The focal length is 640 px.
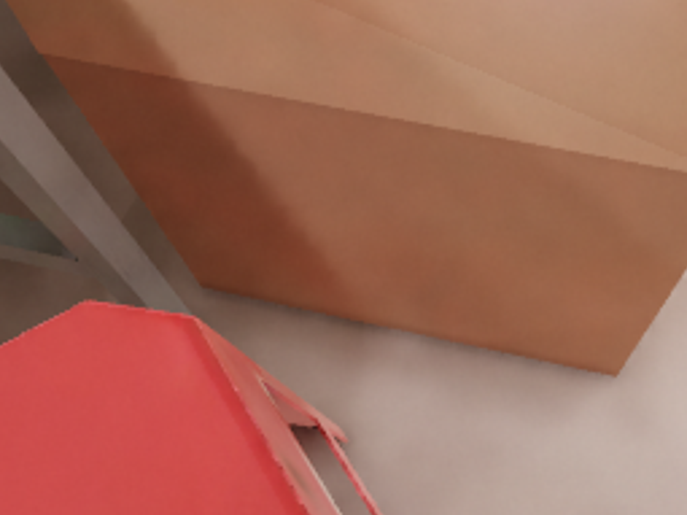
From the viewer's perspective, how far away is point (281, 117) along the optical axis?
561mm

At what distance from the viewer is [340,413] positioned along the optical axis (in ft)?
2.74

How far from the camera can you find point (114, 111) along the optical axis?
2.106 feet

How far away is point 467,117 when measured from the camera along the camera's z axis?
0.48 meters

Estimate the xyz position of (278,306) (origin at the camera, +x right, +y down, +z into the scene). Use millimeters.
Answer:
(-69, 65, 928)

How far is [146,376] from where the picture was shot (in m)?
0.37

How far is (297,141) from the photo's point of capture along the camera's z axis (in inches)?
22.97

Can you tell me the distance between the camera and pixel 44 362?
0.39 metres

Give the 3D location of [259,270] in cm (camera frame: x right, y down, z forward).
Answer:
(-8.7, 1.4, 85.2)

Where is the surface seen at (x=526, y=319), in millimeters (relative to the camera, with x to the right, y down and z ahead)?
(232, 73, 735)

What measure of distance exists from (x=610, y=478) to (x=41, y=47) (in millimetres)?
743

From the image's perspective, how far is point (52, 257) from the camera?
0.77 metres

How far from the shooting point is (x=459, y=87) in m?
0.46
